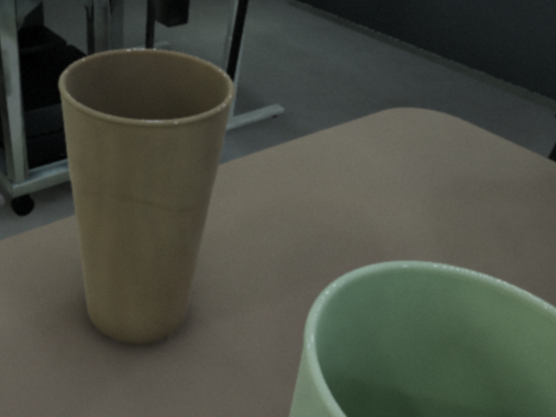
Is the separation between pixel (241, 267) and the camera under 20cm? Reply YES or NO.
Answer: NO.
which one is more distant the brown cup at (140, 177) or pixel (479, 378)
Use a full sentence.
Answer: Out of the brown cup at (140, 177) and pixel (479, 378), the one further from the camera is the brown cup at (140, 177).
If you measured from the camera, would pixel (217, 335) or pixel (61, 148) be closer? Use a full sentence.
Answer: Of pixel (217, 335) and pixel (61, 148), the shallower in depth is pixel (217, 335).
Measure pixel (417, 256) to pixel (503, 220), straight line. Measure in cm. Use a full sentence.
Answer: Measured in 3D, the distance from pixel (417, 256) to pixel (503, 220) is 10.1cm.
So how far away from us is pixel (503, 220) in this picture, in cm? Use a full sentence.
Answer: In camera coordinates, pixel (503, 220) has a depth of 54.3cm.
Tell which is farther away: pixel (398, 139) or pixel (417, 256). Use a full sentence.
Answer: In terms of distance to the camera, between pixel (398, 139) and pixel (417, 256) the larger belongs to pixel (398, 139).
